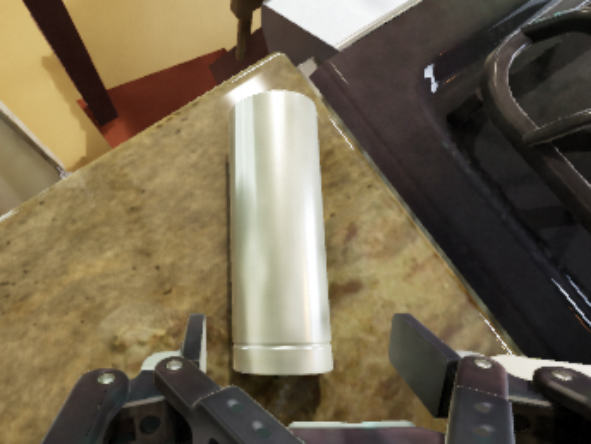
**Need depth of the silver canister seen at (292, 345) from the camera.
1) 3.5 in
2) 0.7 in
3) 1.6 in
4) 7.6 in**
4) 7.6 in

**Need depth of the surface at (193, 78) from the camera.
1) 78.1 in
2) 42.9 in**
2) 42.9 in

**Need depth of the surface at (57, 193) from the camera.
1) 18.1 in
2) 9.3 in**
2) 9.3 in

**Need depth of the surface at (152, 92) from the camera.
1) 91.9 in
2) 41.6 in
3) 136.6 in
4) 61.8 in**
2) 41.6 in

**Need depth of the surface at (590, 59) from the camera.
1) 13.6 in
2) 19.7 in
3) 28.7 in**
1) 13.6 in

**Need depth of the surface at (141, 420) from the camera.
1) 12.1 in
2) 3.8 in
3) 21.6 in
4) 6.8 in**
2) 3.8 in

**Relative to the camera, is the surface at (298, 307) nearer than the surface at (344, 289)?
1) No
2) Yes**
2) Yes

